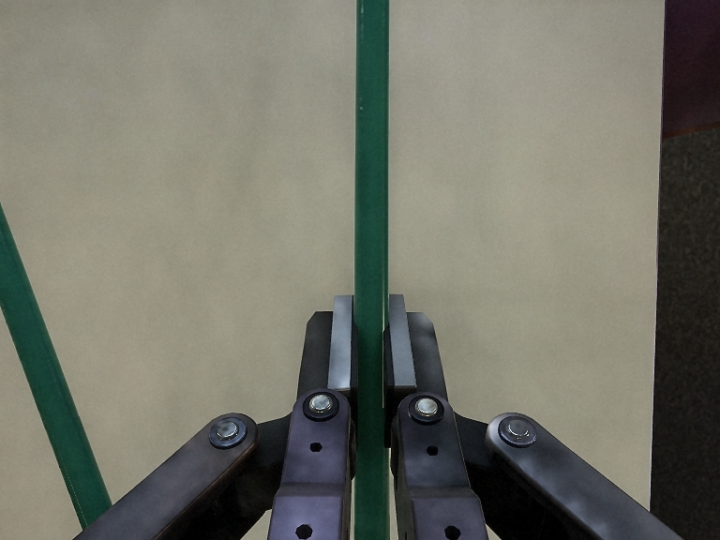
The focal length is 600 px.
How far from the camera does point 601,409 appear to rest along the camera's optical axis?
9.45 inches

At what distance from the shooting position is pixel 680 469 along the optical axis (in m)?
0.991

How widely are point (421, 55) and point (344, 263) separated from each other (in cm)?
8.6

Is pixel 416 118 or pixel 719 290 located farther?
pixel 719 290

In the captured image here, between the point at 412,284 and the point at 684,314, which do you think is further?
the point at 684,314

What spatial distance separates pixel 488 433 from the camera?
12.1 centimetres

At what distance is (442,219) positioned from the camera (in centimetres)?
23.7

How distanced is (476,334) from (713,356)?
0.924 metres

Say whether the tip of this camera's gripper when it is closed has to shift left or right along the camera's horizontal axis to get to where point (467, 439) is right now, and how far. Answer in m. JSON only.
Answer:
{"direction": "right", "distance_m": 0.019}

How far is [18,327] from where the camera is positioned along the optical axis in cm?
14.8

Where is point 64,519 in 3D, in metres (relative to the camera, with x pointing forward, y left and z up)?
(0.239, 0.117, -0.099)

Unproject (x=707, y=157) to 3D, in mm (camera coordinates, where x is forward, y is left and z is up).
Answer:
(973, -561, 181)

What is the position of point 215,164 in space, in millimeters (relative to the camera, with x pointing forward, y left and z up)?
(235, 56, 41)

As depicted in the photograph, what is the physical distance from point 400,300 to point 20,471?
181mm

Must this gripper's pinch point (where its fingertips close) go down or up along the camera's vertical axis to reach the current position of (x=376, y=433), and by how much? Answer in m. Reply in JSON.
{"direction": "down", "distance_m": 0.025}

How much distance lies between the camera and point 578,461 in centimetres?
11.5

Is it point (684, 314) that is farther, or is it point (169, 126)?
point (684, 314)

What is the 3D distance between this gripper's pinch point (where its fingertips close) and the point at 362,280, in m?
0.023

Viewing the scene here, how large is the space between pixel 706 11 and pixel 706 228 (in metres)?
0.774

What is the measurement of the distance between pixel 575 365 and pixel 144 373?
170mm

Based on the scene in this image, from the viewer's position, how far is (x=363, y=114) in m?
0.152

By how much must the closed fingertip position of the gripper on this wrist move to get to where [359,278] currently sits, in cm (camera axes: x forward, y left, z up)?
(-1.9, 0.3, 1.2)

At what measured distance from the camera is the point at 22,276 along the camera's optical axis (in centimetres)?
15.2

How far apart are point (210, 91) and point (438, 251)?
108mm

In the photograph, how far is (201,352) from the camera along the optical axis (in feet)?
0.779
